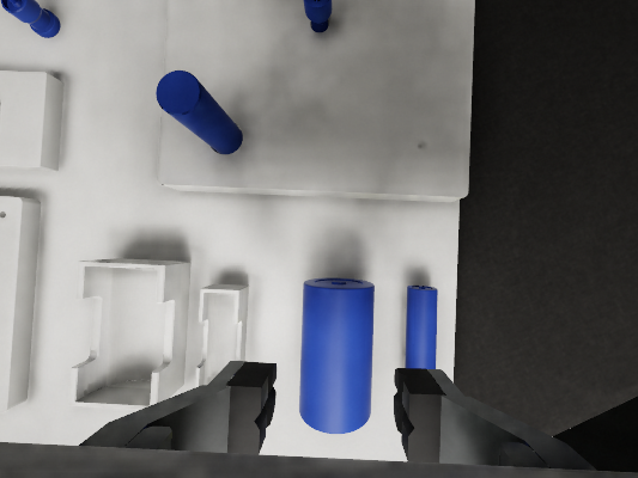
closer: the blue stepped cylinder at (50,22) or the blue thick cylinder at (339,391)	blue thick cylinder
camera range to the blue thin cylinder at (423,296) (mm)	115
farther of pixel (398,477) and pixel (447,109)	pixel (447,109)
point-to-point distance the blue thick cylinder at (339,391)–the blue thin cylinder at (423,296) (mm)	55
